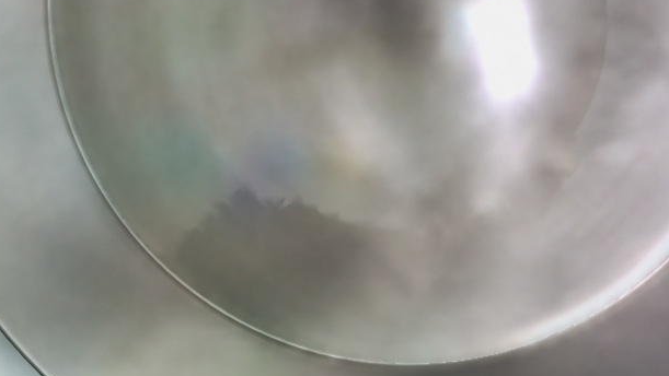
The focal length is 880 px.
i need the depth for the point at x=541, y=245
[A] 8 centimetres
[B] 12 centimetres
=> [A] 8 centimetres
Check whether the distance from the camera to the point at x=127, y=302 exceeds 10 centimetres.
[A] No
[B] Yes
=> [A] No
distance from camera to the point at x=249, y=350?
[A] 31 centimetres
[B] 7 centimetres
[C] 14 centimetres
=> [B] 7 centimetres
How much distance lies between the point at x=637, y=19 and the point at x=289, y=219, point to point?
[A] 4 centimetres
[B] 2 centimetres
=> [A] 4 centimetres
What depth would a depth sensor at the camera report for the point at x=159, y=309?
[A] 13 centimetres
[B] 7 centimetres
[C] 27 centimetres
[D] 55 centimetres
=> [B] 7 centimetres
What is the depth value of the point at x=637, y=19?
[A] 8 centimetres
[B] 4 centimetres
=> [A] 8 centimetres
